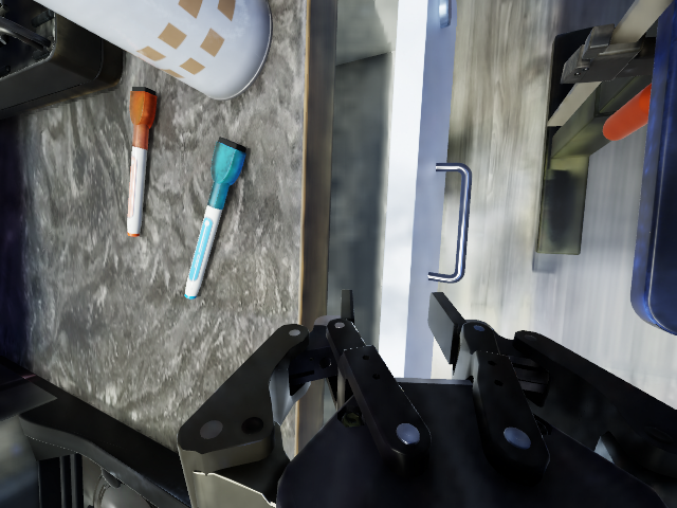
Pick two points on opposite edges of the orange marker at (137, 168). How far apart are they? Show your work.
Actual size ≈ 9.1 cm
Edges: (132, 235), (141, 124)
Apparent size = √((141 − 132)² + (235 − 124)²) = 111 px
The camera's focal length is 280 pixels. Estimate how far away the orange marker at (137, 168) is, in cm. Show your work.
Depth = focal length × actual size / apparent size = 280 × 9.1 / 111 = 23.0 cm
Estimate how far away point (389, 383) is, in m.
0.080
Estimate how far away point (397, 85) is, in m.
0.184
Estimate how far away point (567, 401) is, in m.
0.094
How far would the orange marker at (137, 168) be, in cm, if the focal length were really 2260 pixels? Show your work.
Depth = focal length × actual size / apparent size = 2260 × 9.1 / 111 = 185.3 cm
